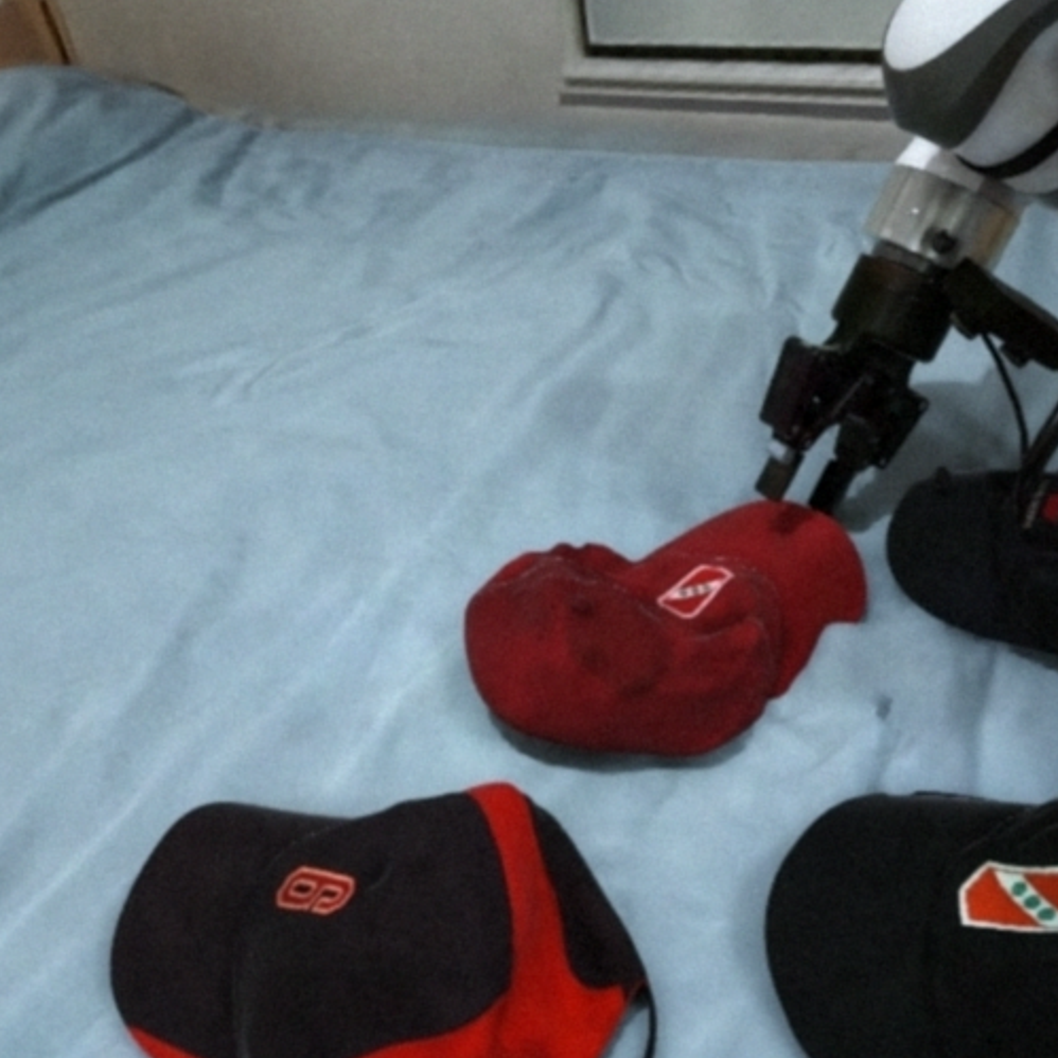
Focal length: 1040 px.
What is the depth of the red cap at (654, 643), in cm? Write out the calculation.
Actual span ≈ 25.5 cm
Edge pixels: (473, 683), (867, 598)
Apparent span = √((867 − 473)² + (683 − 598)²) = 403 px
Depth = focal length × actual span ÷ apparent span = 1040 × 25.5 ÷ 403 = 65.8 cm
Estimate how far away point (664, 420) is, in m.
0.892
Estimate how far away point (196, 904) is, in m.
0.511
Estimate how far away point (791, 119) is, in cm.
175.8
